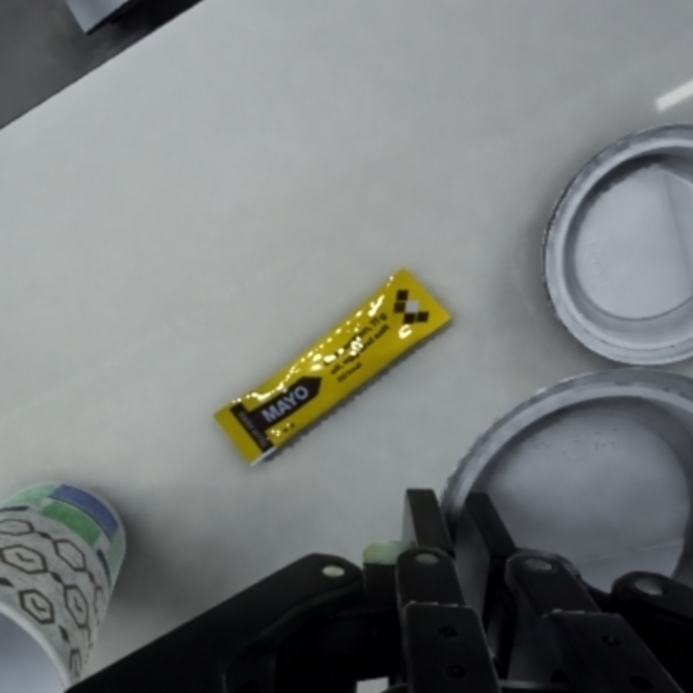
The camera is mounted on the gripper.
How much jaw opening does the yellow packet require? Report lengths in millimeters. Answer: about 27 millimetres
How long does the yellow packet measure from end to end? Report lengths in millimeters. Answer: about 110 millimetres
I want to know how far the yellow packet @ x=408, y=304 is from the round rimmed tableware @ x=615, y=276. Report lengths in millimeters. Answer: about 87 millimetres
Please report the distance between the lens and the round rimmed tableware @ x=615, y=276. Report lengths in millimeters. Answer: about 274 millimetres
